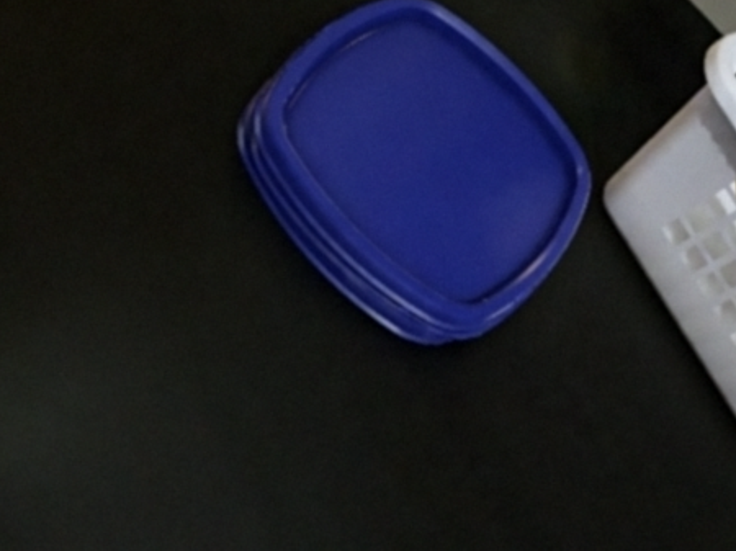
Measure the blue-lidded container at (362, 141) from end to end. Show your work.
Actual size ~ 17.2 cm
Edge pixels: (297, 49), (536, 287)
Apparent size = sqrt((536 - 297)**2 + (287 - 49)**2) = 337 px
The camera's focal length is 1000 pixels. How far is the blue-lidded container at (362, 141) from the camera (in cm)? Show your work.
Depth = focal length * actual size / apparent size = 1000 * 17.2 / 337 = 51.0 cm
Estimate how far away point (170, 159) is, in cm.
48.1
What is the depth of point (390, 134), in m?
0.518
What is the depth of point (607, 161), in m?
0.622
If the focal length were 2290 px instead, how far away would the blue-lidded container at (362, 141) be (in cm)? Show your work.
Depth = focal length * actual size / apparent size = 2290 * 17.2 / 337 = 116.9 cm
